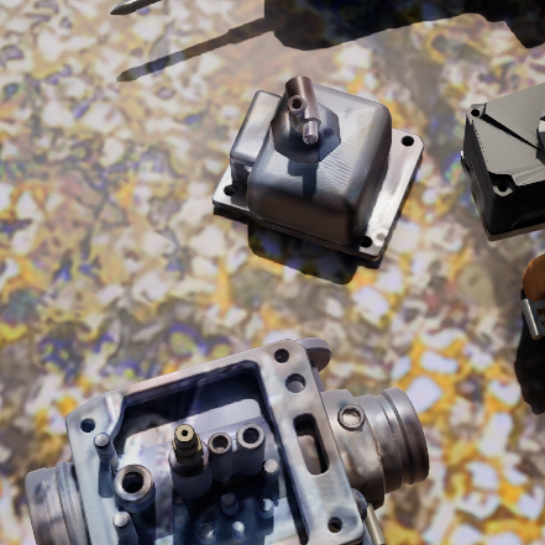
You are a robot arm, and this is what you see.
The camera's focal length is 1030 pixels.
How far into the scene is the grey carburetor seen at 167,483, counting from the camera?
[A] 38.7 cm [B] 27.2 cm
B
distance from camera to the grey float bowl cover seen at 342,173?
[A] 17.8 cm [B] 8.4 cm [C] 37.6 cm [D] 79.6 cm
C
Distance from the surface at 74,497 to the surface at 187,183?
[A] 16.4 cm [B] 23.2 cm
A
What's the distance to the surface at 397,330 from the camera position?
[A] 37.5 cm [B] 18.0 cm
A
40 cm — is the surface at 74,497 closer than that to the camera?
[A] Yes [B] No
A
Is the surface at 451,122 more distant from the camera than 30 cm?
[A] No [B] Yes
B
